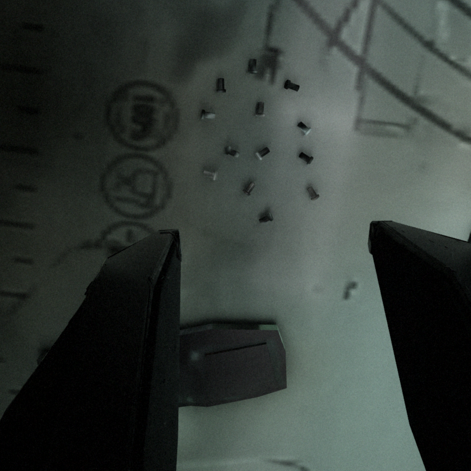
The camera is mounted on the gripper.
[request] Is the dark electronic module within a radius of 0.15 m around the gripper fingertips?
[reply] yes
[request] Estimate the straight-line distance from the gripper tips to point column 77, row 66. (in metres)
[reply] approx 0.076 m
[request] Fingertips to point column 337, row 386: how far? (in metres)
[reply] The gap is 0.089 m.
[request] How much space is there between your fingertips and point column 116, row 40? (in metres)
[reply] Point column 116, row 40 is 0.073 m away.
